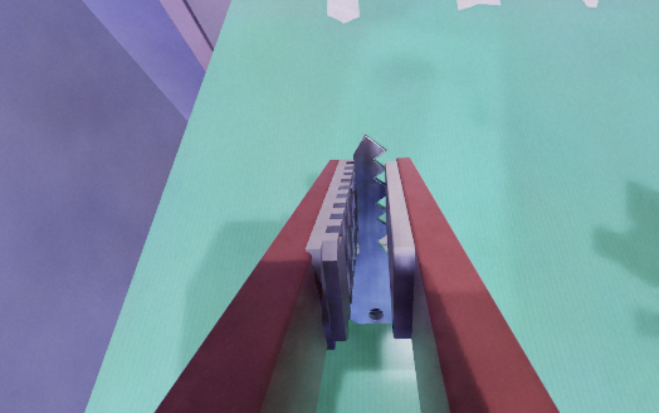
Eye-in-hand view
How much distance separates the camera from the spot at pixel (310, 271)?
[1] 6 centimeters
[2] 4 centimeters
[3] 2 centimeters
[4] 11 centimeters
2
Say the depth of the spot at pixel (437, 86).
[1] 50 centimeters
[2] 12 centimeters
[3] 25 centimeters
3
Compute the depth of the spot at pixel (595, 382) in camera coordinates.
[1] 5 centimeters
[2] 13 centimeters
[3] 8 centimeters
2
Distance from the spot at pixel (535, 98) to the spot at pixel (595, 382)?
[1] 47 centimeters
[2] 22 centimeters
2
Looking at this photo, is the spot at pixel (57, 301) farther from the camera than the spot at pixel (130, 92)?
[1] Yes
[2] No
2
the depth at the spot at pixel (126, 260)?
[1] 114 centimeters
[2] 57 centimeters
2
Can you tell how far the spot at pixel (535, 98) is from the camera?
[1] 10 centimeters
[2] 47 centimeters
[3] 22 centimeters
3
